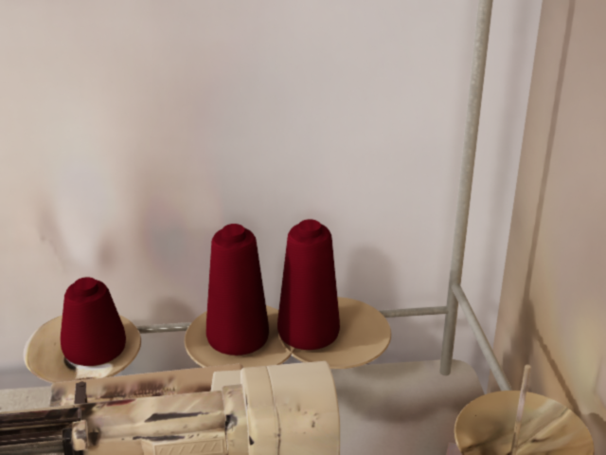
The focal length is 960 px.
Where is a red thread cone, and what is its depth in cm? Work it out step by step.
Position in the image: (245, 321)
Endpoints: (237, 223), (237, 355)
Apparent size = 355 - 223 = 132 px
True size: about 12.6 cm
Depth = focal length * true size / apparent size = 960 * 12.6 / 132 = 91.6 cm
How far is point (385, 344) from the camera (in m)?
0.909
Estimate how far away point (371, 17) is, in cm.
88.5
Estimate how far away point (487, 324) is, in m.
1.098
